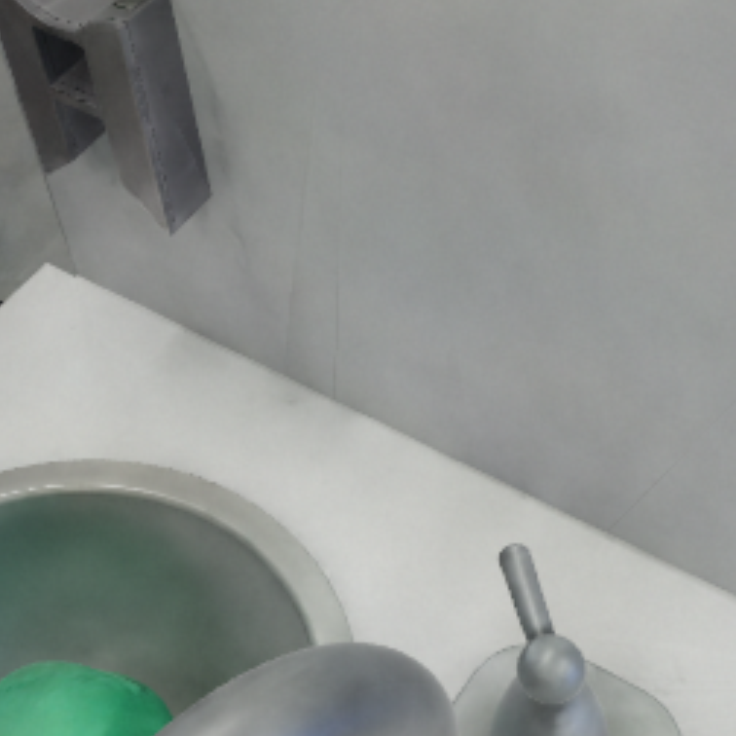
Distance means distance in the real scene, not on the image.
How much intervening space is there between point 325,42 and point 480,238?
0.058 metres

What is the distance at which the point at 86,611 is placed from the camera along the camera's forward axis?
1.531 feet

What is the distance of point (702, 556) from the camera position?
0.405m

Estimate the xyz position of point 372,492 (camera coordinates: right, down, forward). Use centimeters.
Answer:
(0.1, 3.6, 44.0)

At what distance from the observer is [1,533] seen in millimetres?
452

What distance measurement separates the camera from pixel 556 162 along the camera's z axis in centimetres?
33.2

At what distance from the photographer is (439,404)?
0.429 m

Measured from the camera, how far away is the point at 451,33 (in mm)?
324

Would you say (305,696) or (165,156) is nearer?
(305,696)

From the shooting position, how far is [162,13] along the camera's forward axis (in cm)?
37.2

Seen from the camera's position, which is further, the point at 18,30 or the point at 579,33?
the point at 18,30

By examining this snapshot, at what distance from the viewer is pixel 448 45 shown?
1.073 feet

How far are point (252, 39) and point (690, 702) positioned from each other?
7.80 inches

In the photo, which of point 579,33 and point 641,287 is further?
point 641,287

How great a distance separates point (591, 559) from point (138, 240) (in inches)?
6.49

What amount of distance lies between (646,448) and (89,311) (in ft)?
0.644

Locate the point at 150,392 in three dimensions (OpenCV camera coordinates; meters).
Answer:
(-0.066, 0.008, 0.470)
